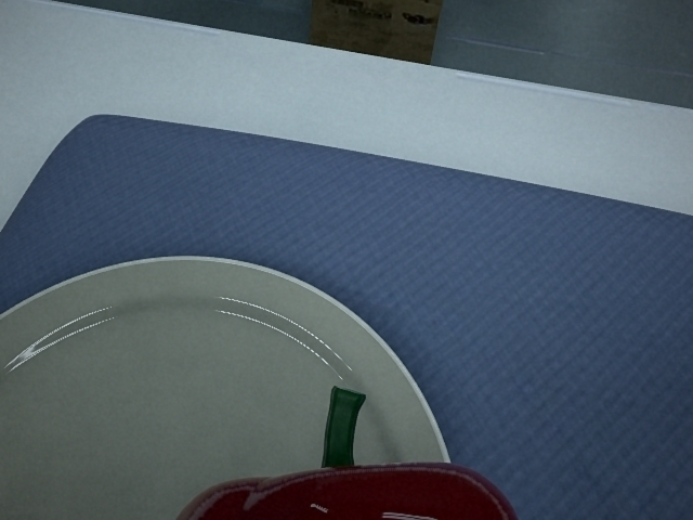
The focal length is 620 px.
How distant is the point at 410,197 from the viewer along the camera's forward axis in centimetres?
28.4

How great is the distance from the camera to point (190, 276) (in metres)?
0.238

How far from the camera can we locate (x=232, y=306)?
235mm

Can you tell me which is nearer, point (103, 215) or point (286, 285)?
point (286, 285)

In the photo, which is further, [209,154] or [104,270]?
[209,154]

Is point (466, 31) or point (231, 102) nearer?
point (231, 102)

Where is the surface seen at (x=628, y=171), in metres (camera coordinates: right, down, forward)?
(0.162, -0.051, 0.354)

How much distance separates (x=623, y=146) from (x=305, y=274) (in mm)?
221

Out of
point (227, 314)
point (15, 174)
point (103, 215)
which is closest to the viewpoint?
point (227, 314)

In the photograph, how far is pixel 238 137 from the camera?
0.998ft

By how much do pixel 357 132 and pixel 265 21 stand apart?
1.263m

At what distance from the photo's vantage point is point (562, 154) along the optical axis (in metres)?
0.359

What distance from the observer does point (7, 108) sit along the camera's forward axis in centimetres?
36.4

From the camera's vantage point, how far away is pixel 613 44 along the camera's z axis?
1.497 m

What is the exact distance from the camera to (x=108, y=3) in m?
1.516

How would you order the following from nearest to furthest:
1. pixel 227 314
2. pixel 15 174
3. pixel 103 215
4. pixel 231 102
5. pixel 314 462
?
pixel 314 462 < pixel 227 314 < pixel 103 215 < pixel 15 174 < pixel 231 102

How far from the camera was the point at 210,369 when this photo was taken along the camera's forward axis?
22.8 centimetres

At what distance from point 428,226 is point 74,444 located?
6.49 inches

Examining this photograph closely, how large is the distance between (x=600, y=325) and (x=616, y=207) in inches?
2.61

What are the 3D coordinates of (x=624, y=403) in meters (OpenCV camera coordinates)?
(0.107, 0.055, 0.236)

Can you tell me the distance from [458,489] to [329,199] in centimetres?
18.3

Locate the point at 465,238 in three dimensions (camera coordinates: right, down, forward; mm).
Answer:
(52, -9, 273)

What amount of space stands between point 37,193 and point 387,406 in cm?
18.8
